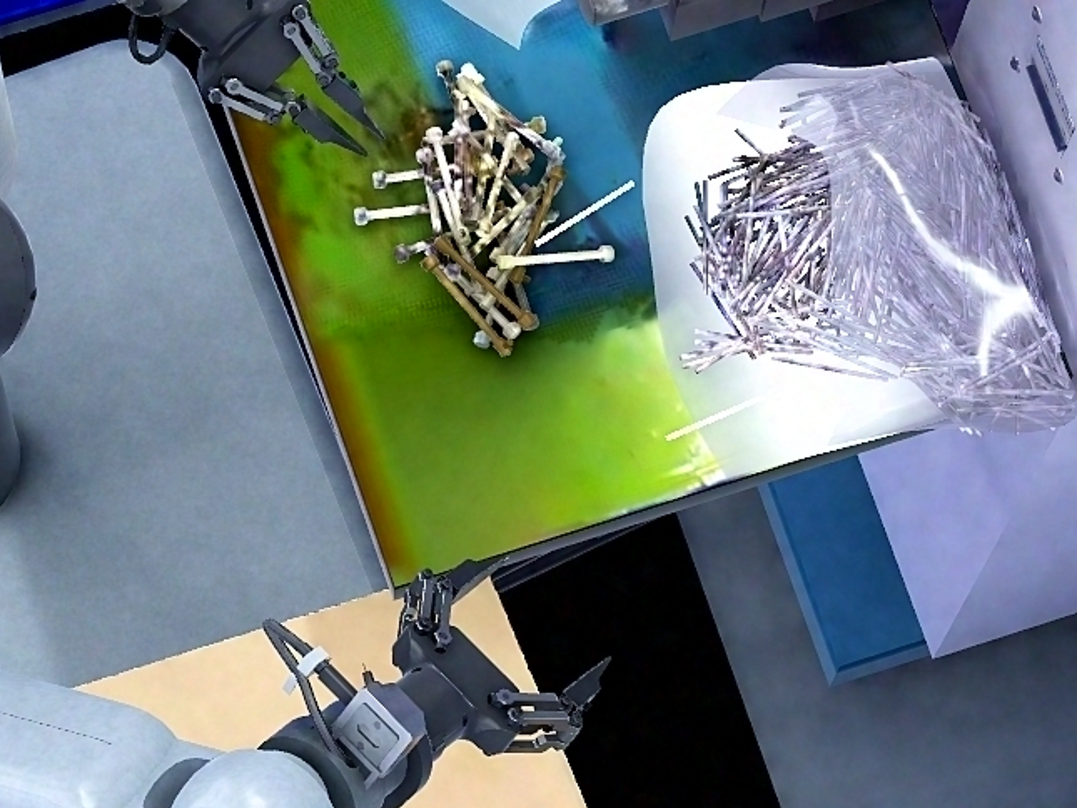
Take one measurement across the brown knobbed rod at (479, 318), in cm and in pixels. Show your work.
Physical span ≈ 8.3 cm
Edge pixels: (425, 258), (510, 352)
Span in the image = √((510 - 425)² + (352 - 258)²) = 127 px
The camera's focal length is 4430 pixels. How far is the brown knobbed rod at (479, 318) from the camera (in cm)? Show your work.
Distance = focal length × physical span / span in the image = 4430 × 8.3 / 127 = 289.5 cm
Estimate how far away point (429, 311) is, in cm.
291.4
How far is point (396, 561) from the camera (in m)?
2.87
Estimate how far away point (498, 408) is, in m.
2.90
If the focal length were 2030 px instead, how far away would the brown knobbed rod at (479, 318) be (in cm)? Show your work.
Distance = focal length × physical span / span in the image = 2030 × 8.3 / 127 = 132.7 cm
